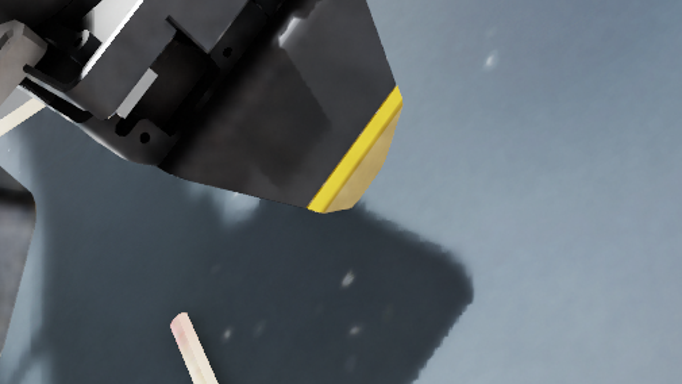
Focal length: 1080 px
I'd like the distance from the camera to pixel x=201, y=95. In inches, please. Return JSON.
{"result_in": 9.2}
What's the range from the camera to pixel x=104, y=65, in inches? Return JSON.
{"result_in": 7.7}
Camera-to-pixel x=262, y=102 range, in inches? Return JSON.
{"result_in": 9.2}
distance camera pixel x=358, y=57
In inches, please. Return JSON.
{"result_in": 9.6}
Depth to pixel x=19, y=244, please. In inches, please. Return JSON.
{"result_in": 9.3}
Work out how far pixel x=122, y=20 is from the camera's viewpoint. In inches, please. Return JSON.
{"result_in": 7.7}
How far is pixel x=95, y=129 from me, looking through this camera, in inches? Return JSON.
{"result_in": 8.7}
